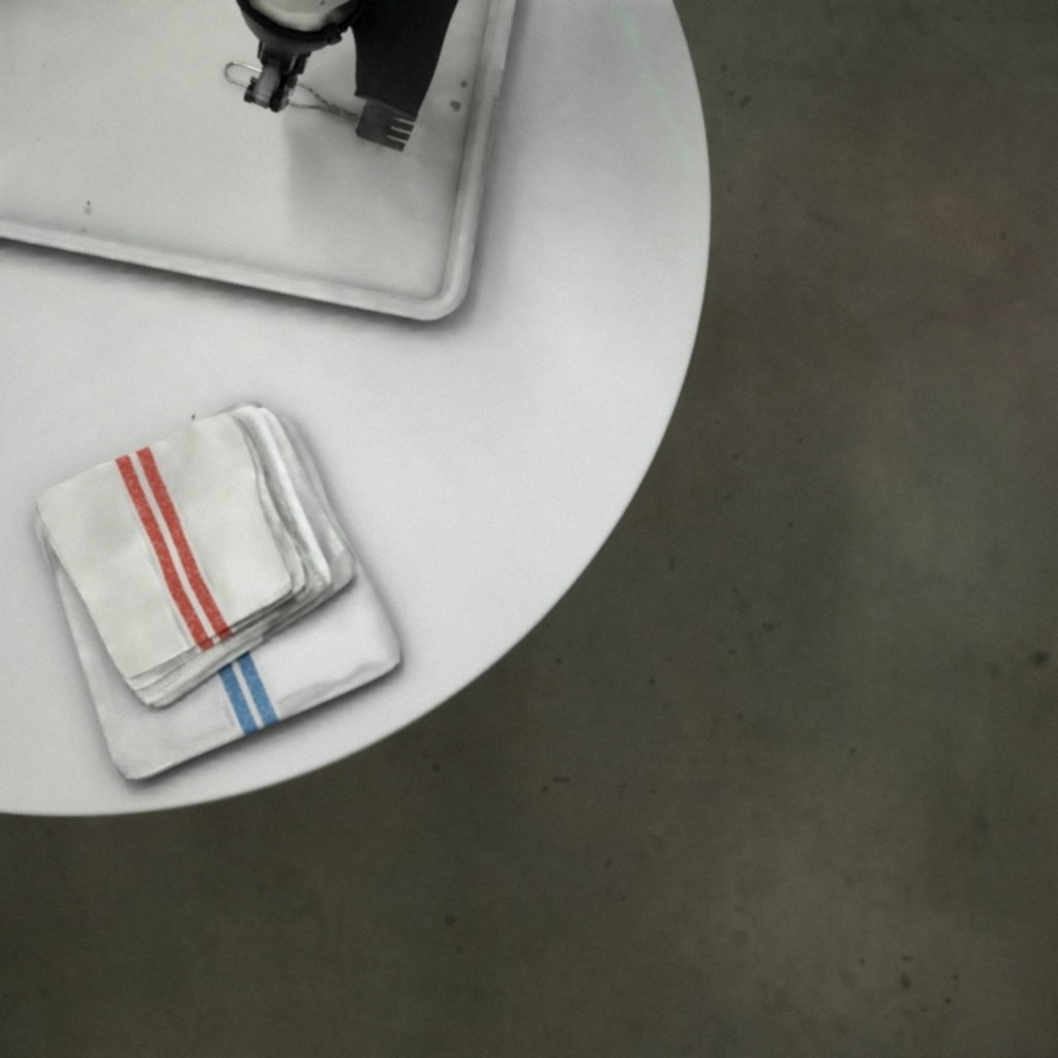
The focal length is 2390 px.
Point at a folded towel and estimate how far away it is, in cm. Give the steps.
Location: (142, 548)
Edges: (86, 607), (310, 487)
Span in pixels = √((310 − 86)² + (607 − 487)²) = 254 px
Physical span ≈ 17.4 cm
Distance from the camera = focal length × physical span / span in pixels = 2390 × 17.4 / 254 = 163.7 cm
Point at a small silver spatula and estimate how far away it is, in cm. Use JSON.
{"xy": [374, 131], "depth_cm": 172.4}
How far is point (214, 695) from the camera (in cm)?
163.5
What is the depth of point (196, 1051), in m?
2.310
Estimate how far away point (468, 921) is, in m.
2.359
